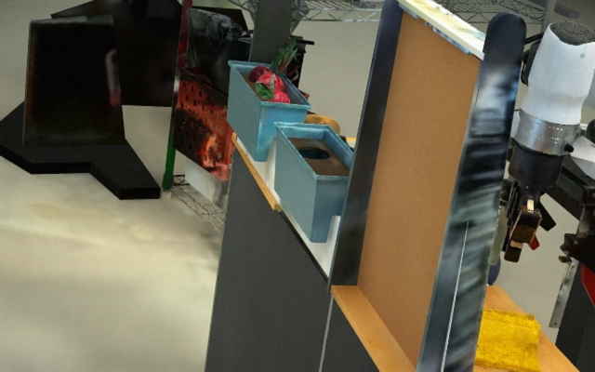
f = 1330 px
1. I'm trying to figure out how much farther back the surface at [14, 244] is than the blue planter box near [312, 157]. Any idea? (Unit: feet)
3.8 ft.
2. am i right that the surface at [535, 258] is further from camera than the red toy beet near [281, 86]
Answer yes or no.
Yes.
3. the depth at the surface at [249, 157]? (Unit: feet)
8.4 ft.
